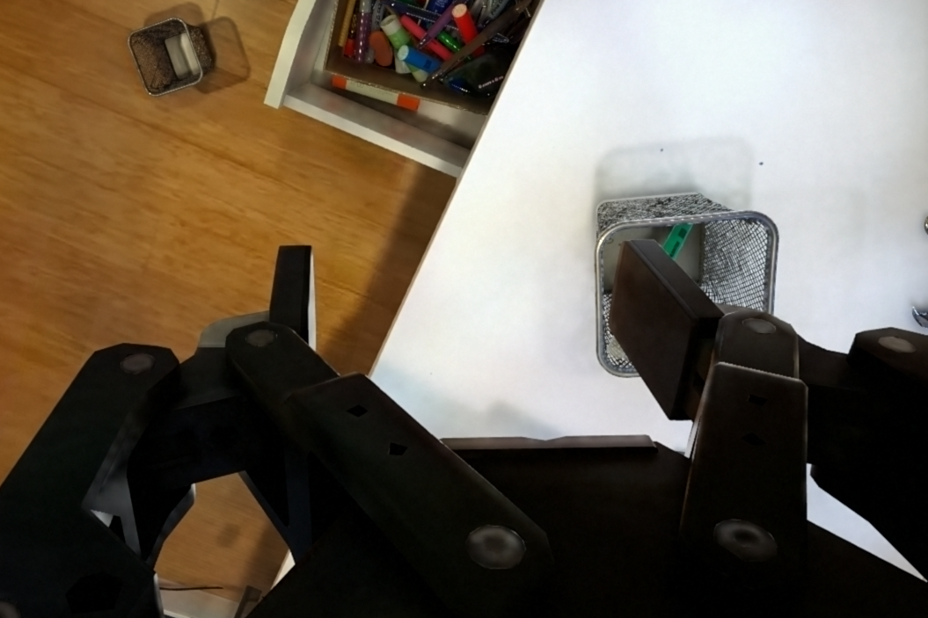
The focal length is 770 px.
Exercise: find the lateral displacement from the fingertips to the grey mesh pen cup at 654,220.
Right by 15.2 cm.
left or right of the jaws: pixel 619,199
Right.
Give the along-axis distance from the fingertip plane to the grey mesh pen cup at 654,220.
24.2 cm.
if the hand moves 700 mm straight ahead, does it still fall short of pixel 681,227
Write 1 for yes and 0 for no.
0
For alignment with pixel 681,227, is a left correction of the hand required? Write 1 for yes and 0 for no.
0
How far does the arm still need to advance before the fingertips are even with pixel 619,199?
34.3 cm.
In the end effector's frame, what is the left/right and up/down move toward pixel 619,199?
Right by 16.9 cm / down by 10.7 cm.
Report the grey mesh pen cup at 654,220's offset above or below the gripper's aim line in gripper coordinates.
Down by 8.3 cm.
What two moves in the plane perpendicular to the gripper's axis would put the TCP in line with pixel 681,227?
Right by 20.2 cm / down by 11.6 cm.
